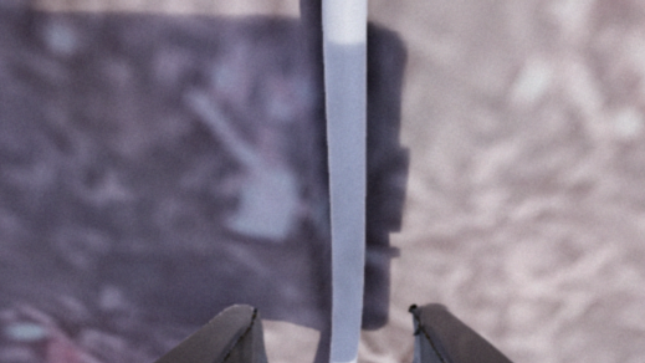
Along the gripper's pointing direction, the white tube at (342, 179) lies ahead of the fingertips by 9 mm.
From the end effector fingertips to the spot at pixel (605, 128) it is 57 mm.
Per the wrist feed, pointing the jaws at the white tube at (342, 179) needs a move up.
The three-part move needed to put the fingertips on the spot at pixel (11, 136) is 62 mm left, 25 mm up and 28 mm forward.
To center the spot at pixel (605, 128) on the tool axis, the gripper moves 45 mm right and 30 mm up.
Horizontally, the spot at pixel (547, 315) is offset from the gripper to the right.
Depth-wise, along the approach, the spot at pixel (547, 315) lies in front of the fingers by 25 mm.
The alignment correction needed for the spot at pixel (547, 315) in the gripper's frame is 46 mm right and 15 mm down.
